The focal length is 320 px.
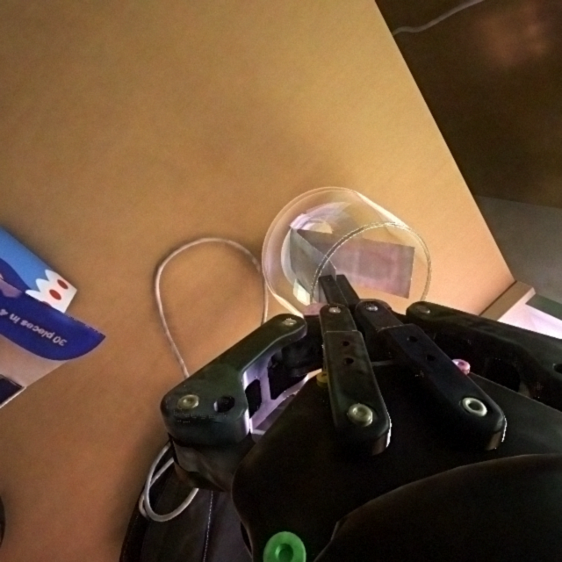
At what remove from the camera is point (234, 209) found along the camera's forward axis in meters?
0.236

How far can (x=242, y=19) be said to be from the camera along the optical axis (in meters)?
0.195

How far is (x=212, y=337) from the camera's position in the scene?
271mm

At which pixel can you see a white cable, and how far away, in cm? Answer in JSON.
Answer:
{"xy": [178, 357], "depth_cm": 22.9}

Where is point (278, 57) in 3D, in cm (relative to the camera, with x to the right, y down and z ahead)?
(-0.1, -14.4, 20.8)

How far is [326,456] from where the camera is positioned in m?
0.070

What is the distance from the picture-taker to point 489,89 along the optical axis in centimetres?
47.4

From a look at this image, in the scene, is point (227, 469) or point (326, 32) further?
point (326, 32)

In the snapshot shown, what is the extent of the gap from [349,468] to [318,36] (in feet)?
0.804

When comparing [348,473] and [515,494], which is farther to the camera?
[348,473]

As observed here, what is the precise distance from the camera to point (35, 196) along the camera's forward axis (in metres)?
0.197

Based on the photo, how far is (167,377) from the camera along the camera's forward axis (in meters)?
0.272

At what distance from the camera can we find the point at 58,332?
0.116 m

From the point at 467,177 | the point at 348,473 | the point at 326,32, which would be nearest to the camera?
the point at 348,473

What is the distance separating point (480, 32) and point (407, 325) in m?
0.512

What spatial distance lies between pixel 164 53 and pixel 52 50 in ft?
0.191

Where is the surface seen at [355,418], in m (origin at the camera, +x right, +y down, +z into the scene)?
(0.016, 0.030, 0.069)

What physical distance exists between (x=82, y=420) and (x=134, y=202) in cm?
18.5
